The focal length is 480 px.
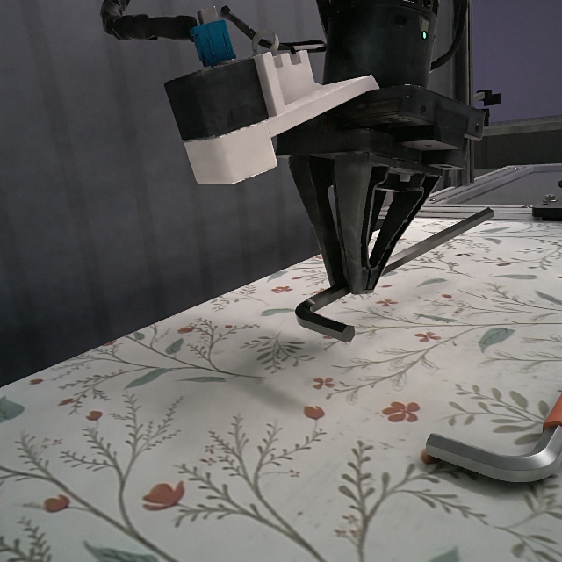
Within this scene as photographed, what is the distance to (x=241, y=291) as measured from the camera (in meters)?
0.409

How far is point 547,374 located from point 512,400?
0.031 meters

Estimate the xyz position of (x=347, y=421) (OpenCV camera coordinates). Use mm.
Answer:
(29, 62, 214)

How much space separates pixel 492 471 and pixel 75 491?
0.157m

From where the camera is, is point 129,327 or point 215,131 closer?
point 215,131

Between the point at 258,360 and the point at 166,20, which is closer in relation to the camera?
the point at 166,20

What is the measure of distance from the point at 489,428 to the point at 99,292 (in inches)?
12.76

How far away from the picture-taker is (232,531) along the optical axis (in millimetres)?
162

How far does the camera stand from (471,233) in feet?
1.647

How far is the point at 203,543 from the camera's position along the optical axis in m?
0.158

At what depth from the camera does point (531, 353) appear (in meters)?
0.251

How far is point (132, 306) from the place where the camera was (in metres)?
0.435

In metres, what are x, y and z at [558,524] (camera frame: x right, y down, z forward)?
(0.085, 0.075, 0.149)

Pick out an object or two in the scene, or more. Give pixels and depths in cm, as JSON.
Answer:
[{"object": "orange hex key", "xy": [549, 443], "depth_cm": 16.9}, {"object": "black hex key", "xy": [305, 310], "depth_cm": 24.7}]

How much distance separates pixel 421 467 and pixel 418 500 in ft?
0.056

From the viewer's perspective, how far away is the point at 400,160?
0.801 feet

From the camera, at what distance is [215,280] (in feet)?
1.642

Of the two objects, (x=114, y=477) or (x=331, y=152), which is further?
(x=331, y=152)
